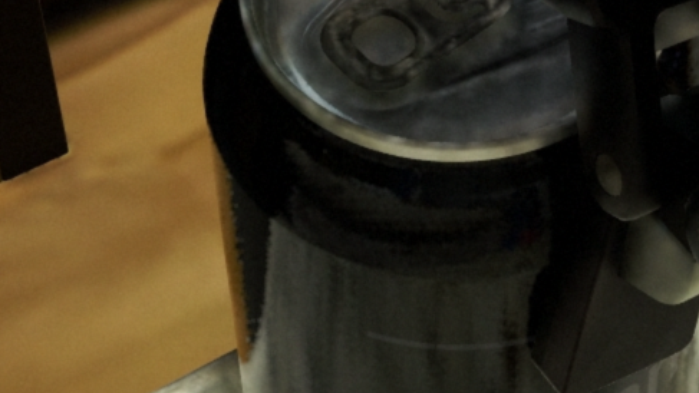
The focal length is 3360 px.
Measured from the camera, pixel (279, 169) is 0.41m away.
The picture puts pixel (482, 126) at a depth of 0.41m.
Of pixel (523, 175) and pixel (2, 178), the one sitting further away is pixel (2, 178).
